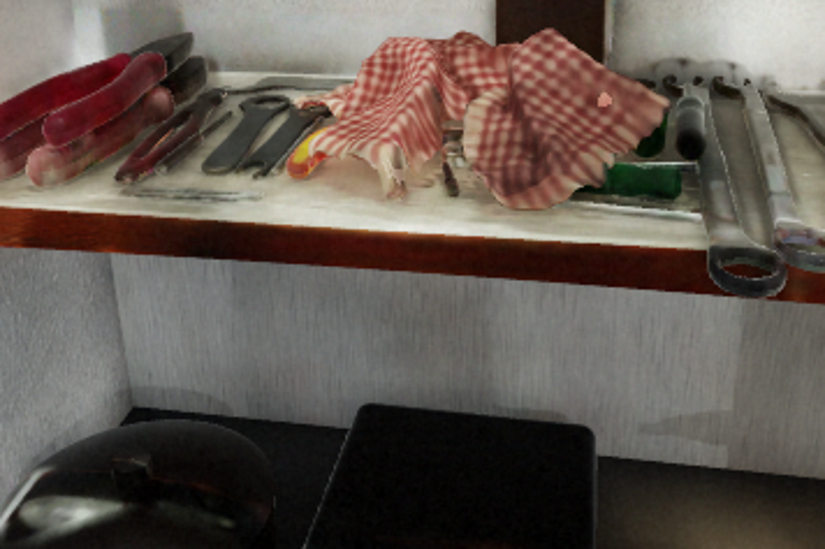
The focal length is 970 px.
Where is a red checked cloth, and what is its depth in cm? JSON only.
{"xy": [529, 154], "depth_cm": 54.3}
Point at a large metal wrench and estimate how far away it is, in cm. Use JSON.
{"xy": [823, 116], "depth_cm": 62.4}
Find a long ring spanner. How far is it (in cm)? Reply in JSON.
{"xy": [712, 181], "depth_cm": 53.1}
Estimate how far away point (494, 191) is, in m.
0.53
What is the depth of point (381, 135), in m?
0.54
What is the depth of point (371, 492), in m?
0.73
